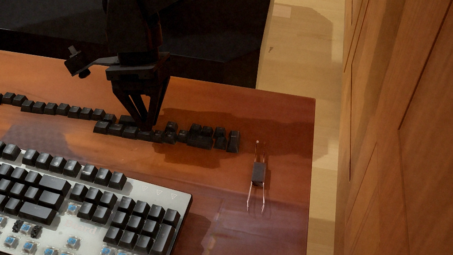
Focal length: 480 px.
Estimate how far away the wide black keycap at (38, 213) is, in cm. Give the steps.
Real size: about 4.1 cm
Endpoints: (20, 208), (53, 218)
Size in the image = sqrt((53 - 20)^2 + (218 - 208)^2) = 34 px
Depth = focal length * real size / size in the image = 480 * 4.1 / 34 = 57.9 cm
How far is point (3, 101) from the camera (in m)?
0.747
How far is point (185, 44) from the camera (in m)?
0.936
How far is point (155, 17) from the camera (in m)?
0.675
